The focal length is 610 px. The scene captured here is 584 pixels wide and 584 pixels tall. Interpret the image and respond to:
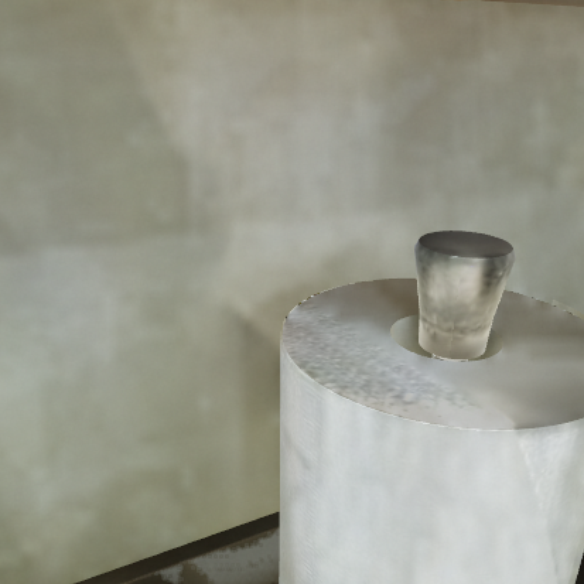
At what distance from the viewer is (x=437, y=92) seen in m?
0.368

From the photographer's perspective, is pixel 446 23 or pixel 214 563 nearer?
pixel 446 23

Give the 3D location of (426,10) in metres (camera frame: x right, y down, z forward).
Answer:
(0.075, -0.157, 0.346)

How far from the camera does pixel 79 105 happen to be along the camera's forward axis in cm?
27.9

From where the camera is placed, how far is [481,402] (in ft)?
0.624

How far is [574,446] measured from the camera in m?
0.185

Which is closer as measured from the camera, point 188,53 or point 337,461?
point 337,461

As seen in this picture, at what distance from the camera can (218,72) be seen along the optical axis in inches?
11.95

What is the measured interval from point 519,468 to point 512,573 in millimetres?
44

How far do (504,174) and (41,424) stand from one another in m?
0.329

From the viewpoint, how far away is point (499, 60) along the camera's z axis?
1.251ft

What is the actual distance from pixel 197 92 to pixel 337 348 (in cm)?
15.5

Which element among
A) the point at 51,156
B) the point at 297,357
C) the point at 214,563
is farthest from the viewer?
the point at 214,563

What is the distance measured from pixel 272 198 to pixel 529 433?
0.205m

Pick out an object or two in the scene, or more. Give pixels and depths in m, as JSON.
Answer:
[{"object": "paper towel holder", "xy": [470, 297], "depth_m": 0.218}]

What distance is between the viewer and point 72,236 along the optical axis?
0.976 ft

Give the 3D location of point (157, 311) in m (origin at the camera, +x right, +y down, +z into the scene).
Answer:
(-0.073, 0.011, 0.332)

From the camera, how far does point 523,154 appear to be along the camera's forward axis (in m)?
0.419
